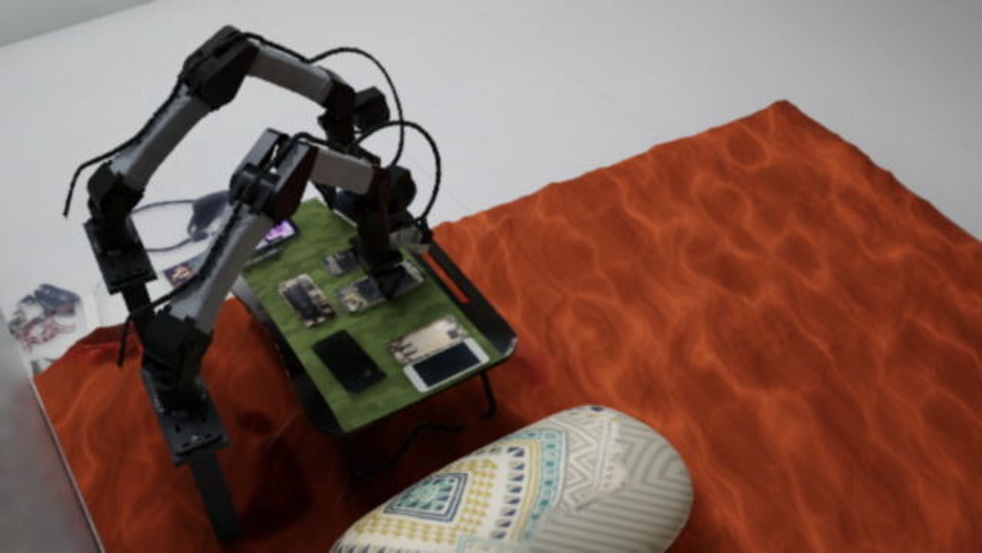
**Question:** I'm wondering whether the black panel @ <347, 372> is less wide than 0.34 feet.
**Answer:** Yes

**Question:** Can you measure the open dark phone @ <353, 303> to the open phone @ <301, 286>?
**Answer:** 0.4 feet

